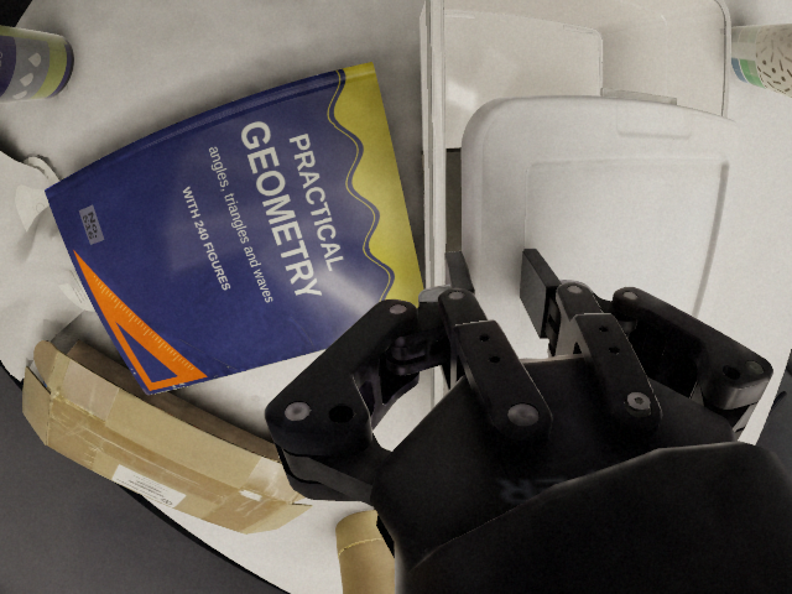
how far from the brown cardboard box at [163, 430] are the gripper tips right now
Measure in cm. Number only. 29.1
Left or right: where is the blue book at [255, 192] relative to the jaws? left
I'm the arm. In my wrist camera, how far is the blue book at [255, 192] above or below where I'm pointing? Measure in cm. 1.6 up
how much further forward from fingertips to the blue book at [255, 192]
Measure in cm. Number only. 7.8
